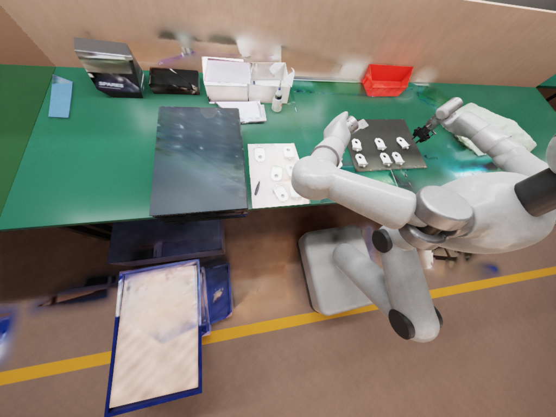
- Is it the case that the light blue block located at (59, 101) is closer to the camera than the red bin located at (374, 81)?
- Yes.
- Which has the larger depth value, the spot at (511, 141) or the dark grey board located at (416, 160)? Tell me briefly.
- The dark grey board located at (416, 160), it's more distant.
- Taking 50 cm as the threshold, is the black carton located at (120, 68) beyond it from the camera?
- Yes.
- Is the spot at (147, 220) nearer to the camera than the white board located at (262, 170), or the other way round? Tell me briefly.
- The white board located at (262, 170).
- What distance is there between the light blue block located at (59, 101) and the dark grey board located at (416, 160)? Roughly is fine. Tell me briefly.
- approx 200 cm
